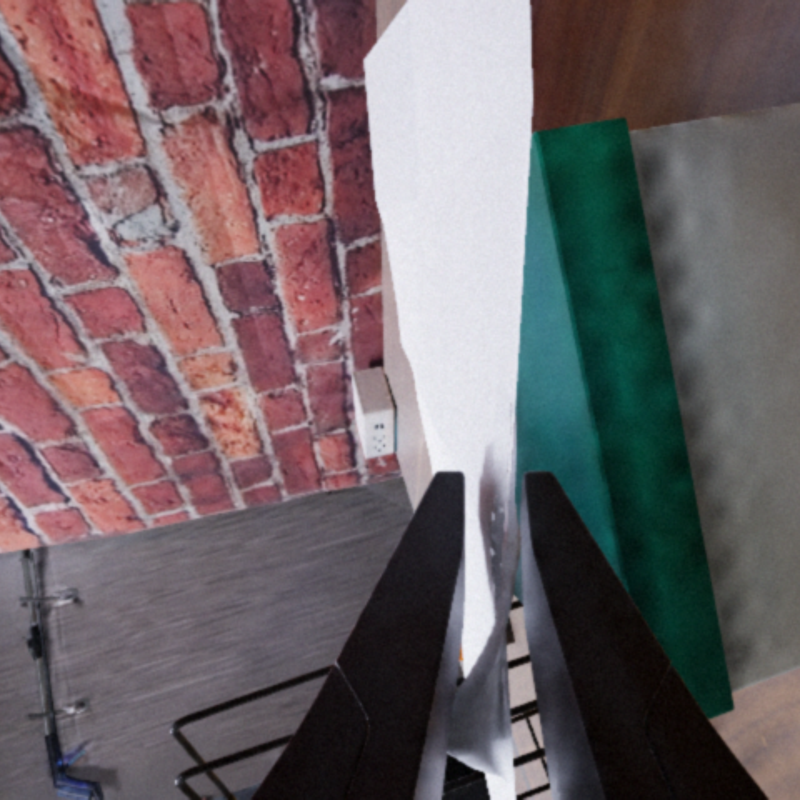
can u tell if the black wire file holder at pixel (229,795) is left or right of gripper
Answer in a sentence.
Relative to my fingers, the black wire file holder at pixel (229,795) is on my left.
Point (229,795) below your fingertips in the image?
Yes.
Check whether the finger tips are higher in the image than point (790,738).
Yes.
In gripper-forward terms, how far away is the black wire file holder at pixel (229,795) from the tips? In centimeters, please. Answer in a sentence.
In the pointing direction, the distance still to close between the jaws and the black wire file holder at pixel (229,795) is 7.0 centimeters.
